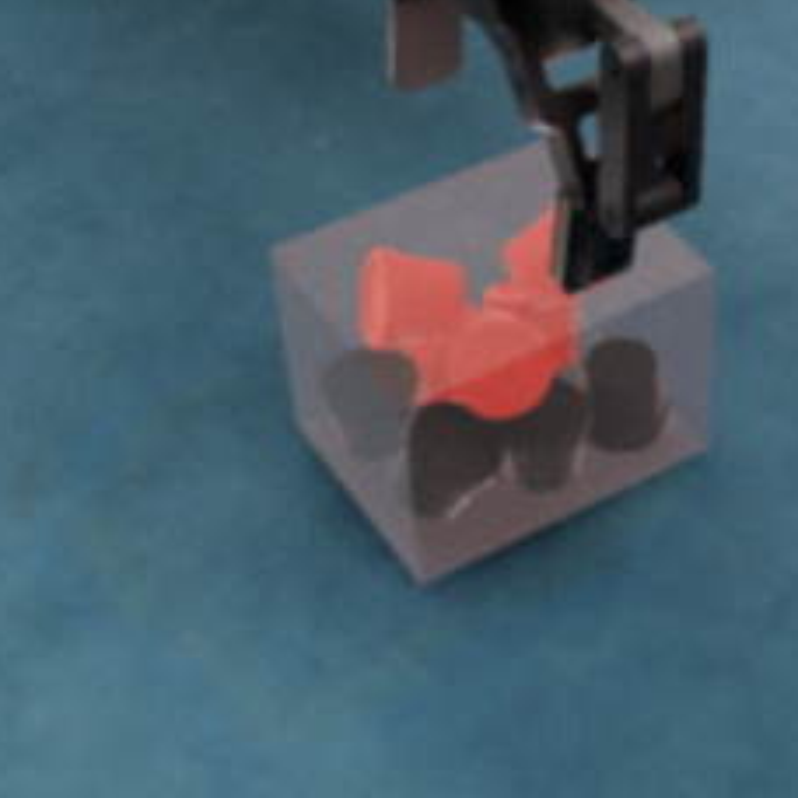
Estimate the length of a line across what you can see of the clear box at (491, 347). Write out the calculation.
Real size ≈ 14.3 cm
Edges: (304, 437), (692, 251)
Size in pixels = √((692 − 304)² + (437 − 251)²) = 430 px
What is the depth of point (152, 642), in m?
0.649
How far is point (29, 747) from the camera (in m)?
0.619
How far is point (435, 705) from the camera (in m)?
0.634
